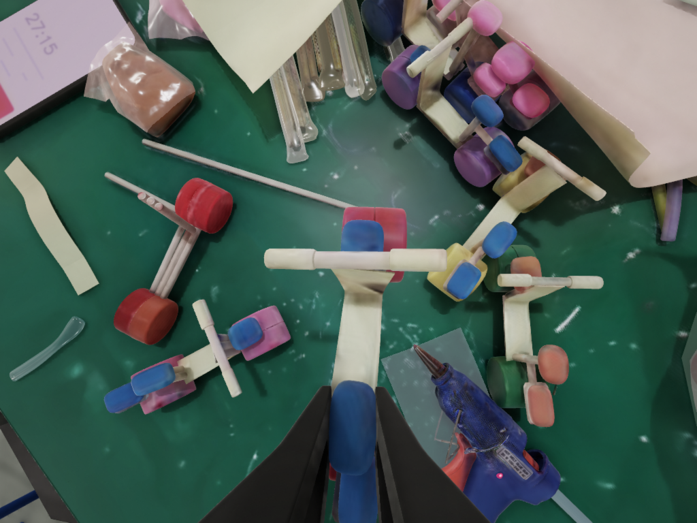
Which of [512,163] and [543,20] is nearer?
[512,163]

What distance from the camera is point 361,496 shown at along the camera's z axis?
0.370ft

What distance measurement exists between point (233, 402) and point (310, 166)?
0.182 meters

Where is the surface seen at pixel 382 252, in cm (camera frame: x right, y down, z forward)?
(1.0, -0.2, 9.3)

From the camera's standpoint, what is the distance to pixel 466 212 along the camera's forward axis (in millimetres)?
249

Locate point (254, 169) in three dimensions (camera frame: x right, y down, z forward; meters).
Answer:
(-0.072, -0.069, 0.255)

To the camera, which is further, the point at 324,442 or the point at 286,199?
the point at 286,199

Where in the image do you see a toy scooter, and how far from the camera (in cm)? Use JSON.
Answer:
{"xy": [354, 500], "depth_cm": 11.3}

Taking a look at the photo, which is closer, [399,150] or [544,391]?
[544,391]

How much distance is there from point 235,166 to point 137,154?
77mm

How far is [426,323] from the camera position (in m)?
0.243

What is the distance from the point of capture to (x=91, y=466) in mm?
239

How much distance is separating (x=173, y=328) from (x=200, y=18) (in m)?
0.225

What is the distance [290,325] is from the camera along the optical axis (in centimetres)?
24.5

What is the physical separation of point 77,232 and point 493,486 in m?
0.341

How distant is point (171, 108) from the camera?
24.3 cm

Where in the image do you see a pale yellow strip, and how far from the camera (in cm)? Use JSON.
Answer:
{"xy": [48, 227], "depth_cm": 24.6}

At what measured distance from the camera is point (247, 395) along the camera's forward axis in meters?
0.241

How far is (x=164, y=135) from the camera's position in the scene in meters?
0.258

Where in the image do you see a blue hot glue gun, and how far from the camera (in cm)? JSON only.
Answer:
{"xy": [487, 448], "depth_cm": 21.2}

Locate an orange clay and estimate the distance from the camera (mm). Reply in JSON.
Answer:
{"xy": [152, 101], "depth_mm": 235}
